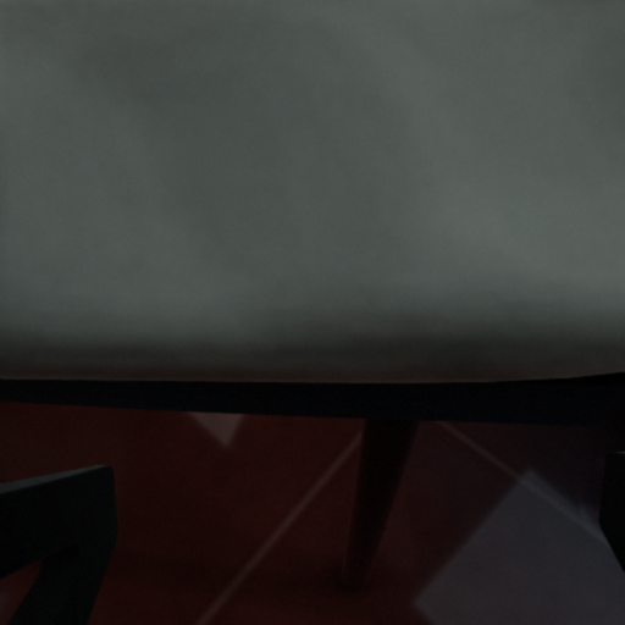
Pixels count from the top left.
The range from the camera to the spot at (x=100, y=394) is 14 centimeters.
The range from the camera to the spot at (x=260, y=573) is 43 centimeters.
Seen from the camera, the spot at (x=451, y=211) lies at a depth of 9 centimeters.
The scene depth at the spot at (x=151, y=173) is 9 centimeters.
The depth of the spot at (x=308, y=112) is 9 centimeters.
As far as I can tell, the spot at (x=402, y=518) is 46 centimeters from the camera.
